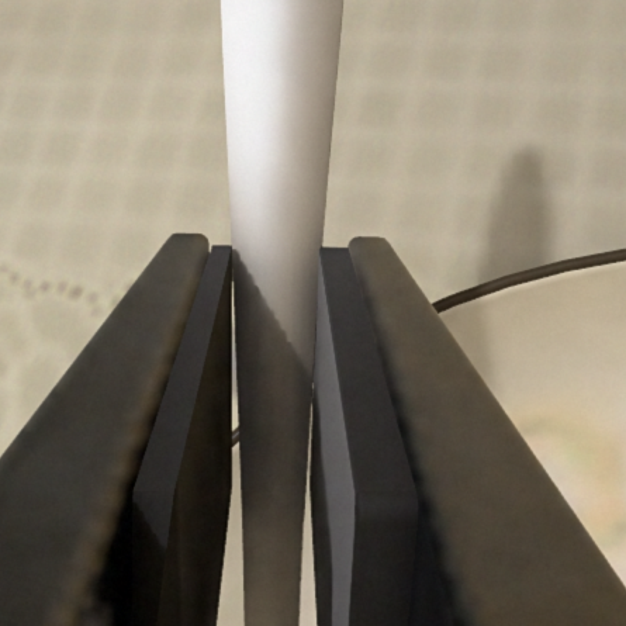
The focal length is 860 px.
Could you estimate how far pixel (242, 64) is from the camera (mm)? -> Somewhere near 90 mm.
How far does pixel (251, 141) lie from the point of view of this shot (mm)? -> About 90 mm.
Which is farther from the spot the photo was taken from, pixel (155, 594) or pixel (144, 314)? -> I'd go with pixel (144, 314).
Please report the distance between the lens and pixel (615, 512). Measure in mm. -> Roughly 143 mm from the viewpoint.
Is pixel (522, 359) more than 100 mm from where the picture was taken? -> yes
What is the distance between pixel (144, 314) and pixel (155, 594), measured point to point (mm)? -> 27 mm
